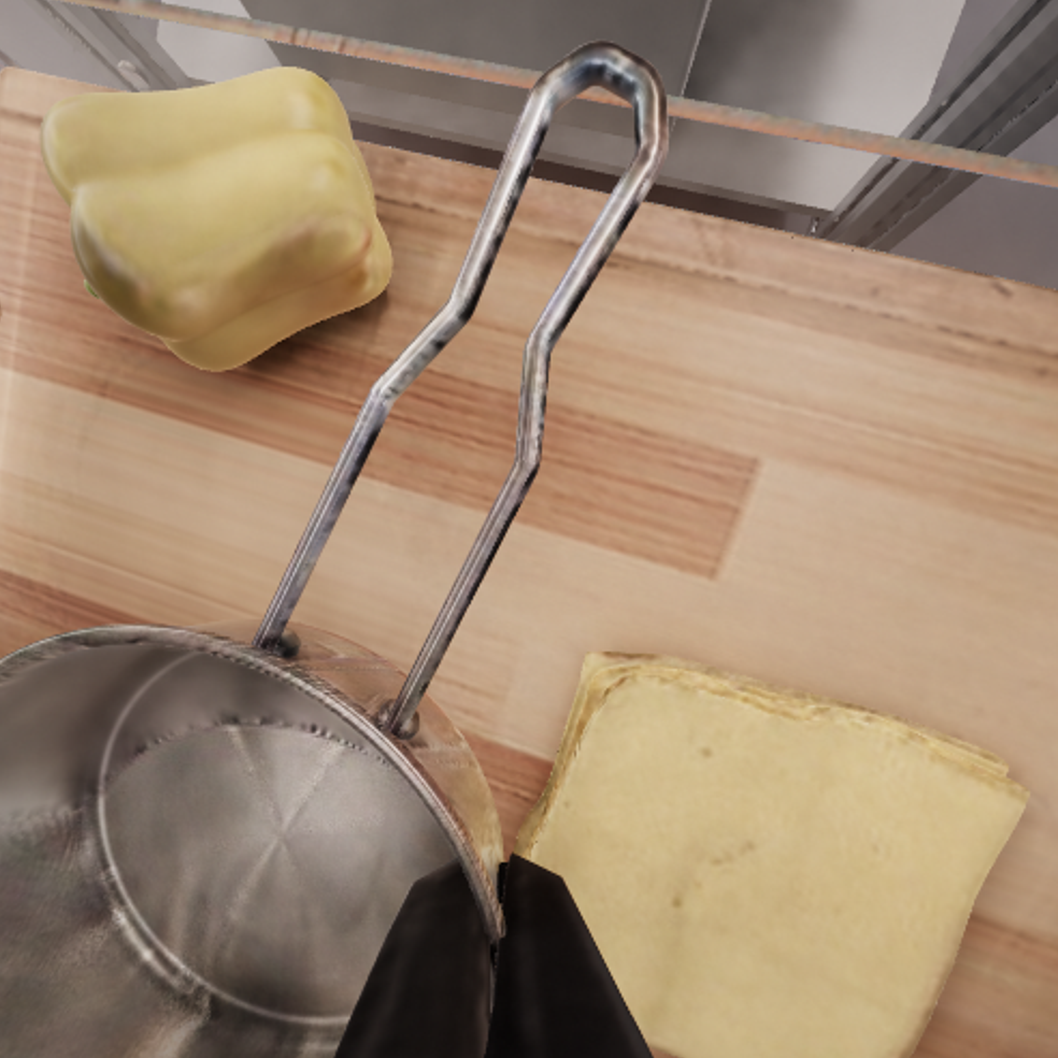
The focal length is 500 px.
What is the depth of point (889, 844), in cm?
12.1
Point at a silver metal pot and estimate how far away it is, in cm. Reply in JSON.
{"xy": [166, 914], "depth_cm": 10.7}
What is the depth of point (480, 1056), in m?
0.05
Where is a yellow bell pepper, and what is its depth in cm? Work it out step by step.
Pixel: (224, 173)
Opposite edges: (75, 258), (365, 161)
Span in the image = √((365 - 75)² + (258 - 161)²) = 306 px
Actual span ≈ 5.7 cm
Distance from the camera = focal length × actual span / span in the image = 500 × 5.7 / 306 = 9.3 cm
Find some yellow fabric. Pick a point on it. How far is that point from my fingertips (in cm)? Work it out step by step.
Where the fingertips would meet: at (489, 911), depth ≈ 8.2 cm
Yellow fabric: at (807, 953), depth ≈ 12.6 cm
Forward = object depth - fingertip depth = 12.6 - 8.2 = 4.4 cm
Right of the fingertips ≈ 8.0 cm
Down from the fingertips ≈ 4.1 cm
Distance = √(forward² + right² + down²) = √(4.4² + 8.0² + 4.1²) = 10.0 cm
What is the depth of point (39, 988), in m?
0.09
